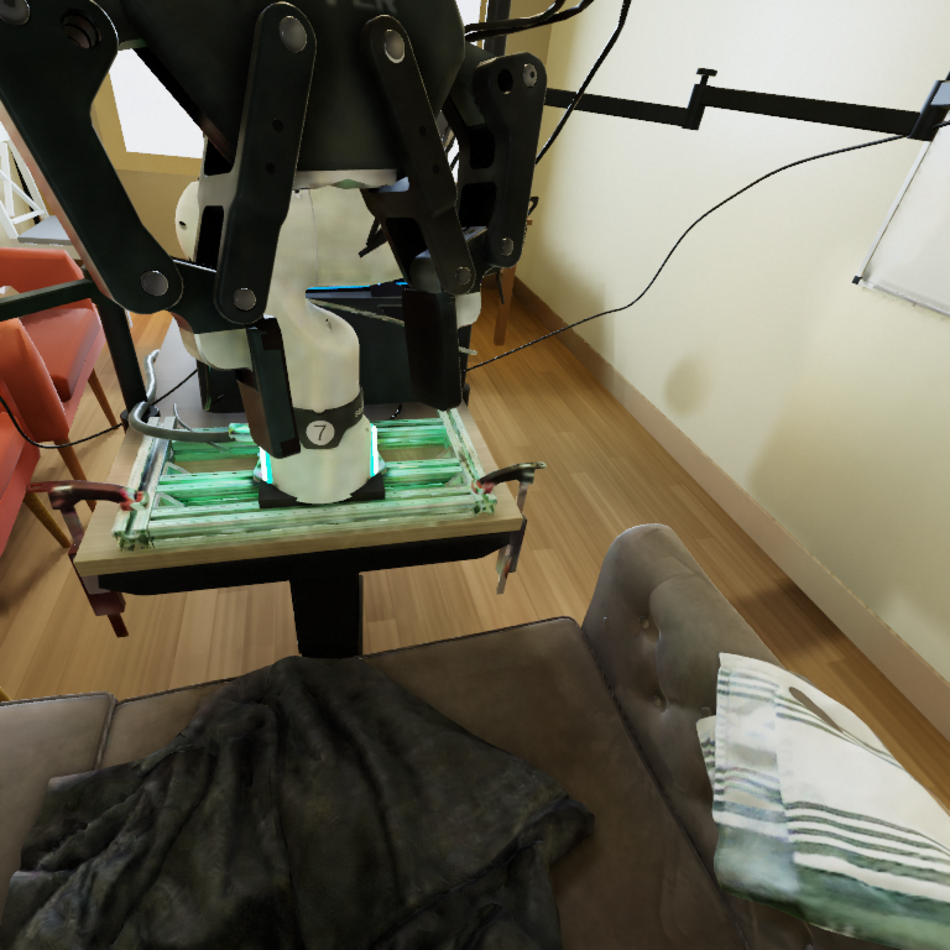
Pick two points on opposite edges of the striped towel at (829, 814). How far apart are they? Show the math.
Real size: about 23.5 cm
Edge pixels: (796, 917), (860, 718)
Size in the image = sqrt((860 - 796)^2 + (917 - 718)^2) = 209 px
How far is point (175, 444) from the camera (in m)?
0.827
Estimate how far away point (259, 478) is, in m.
0.760
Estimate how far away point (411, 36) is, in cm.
13.6
